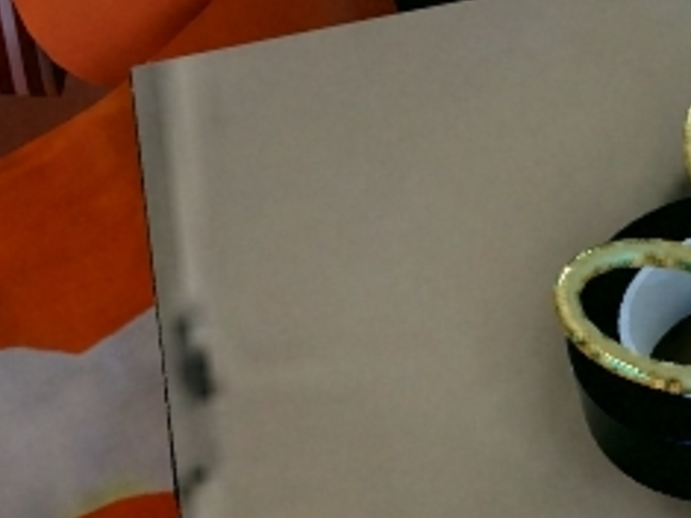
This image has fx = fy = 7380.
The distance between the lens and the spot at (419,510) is 4 feet.
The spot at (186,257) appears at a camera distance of 4 feet.
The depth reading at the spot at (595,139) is 4 feet.
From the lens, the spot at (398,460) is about 4 feet away.
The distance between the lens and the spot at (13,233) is 5 feet.
